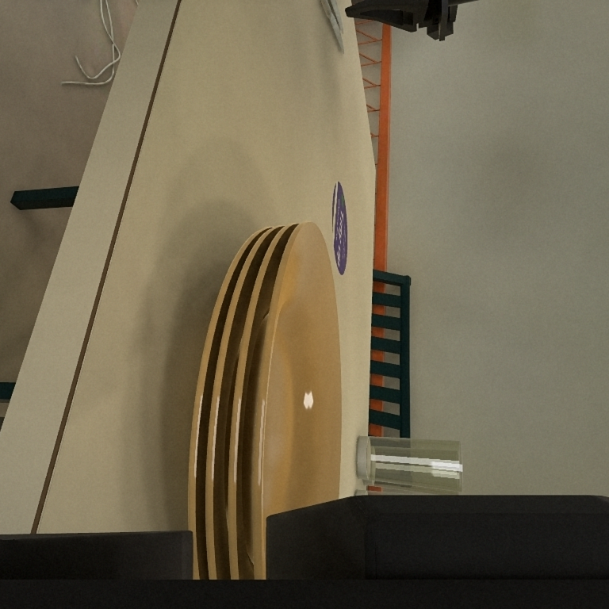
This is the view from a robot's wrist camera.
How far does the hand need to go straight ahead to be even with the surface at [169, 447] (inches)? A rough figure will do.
4 in

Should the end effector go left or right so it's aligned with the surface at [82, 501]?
left

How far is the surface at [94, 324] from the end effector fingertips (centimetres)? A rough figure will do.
9 cm

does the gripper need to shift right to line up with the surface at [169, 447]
no

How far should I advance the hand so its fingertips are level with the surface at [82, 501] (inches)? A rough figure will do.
2 in

